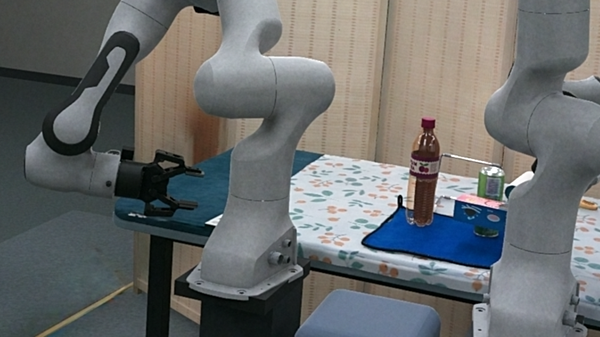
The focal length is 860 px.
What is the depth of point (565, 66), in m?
1.309
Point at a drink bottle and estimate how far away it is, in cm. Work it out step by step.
Location: (428, 156)
Edges: (418, 225), (428, 129)
Span in the image = sqrt((428 - 418)^2 + (225 - 129)^2) = 97 px
Real span: about 21.7 cm
Distance = focal length * real span / span in the image = 860 * 21.7 / 97 = 192.4 cm
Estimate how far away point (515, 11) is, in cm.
243.2
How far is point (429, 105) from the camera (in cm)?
266.7
